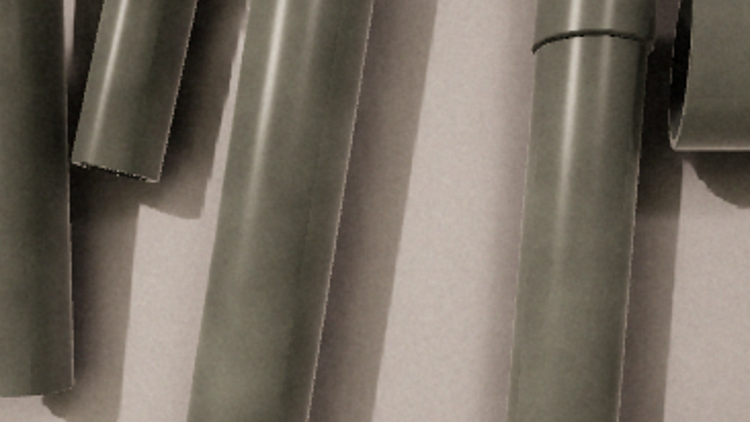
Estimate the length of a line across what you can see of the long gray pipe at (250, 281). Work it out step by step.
Actual size ≈ 2.5 cm
Edges: (209, 275), (327, 294)
Size in pixels = √((327 − 209)² + (294 − 275)²) = 120 px
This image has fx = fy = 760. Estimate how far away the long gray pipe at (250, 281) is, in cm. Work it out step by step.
Depth = focal length × actual size ÷ size in pixels = 760 × 2.5 ÷ 120 = 15.8 cm
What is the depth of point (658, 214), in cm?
15.4
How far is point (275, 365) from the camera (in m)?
0.16
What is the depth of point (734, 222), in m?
0.15
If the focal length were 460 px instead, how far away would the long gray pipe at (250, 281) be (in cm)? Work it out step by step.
Depth = focal length × actual size ÷ size in pixels = 460 × 2.5 ÷ 120 = 9.6 cm
